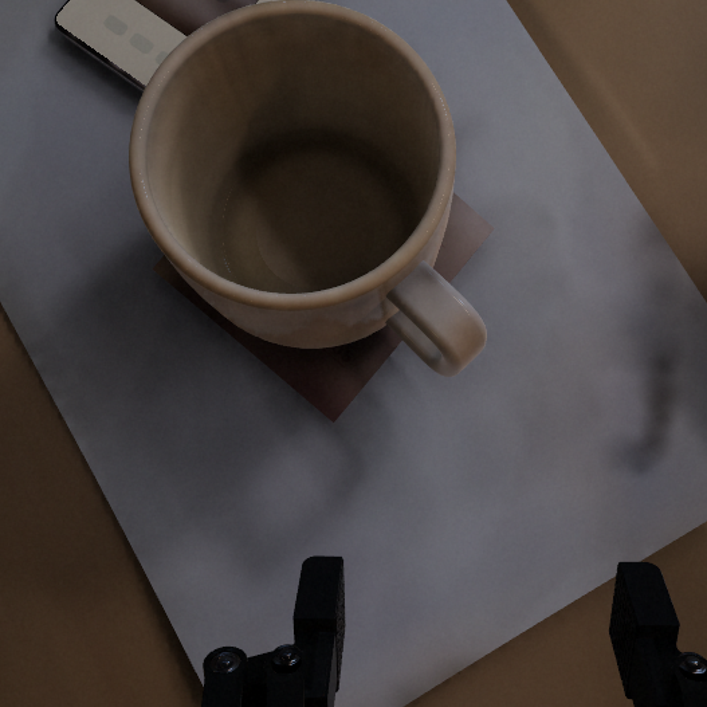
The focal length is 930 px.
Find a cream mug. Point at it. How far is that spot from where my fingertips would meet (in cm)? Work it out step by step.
Where the fingertips would meet: pixel (479, 607), depth: about 18.3 cm
Cream mug: pixel (349, 150), depth: about 32.0 cm
Ahead = object depth - fingertip depth = 32.0 - 18.3 = 13.7 cm
Right of the fingertips: about -3.5 cm
Down from the fingertips: about -12.0 cm
Straight-line distance = sqrt(ahead^2 + right^2 + down^2) = sqrt(13.7^2 + (-3.5)^2 + (-12.0)^2) = 18.5 cm
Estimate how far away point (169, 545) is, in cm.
30.3
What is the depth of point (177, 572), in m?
0.301
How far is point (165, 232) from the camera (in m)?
0.239
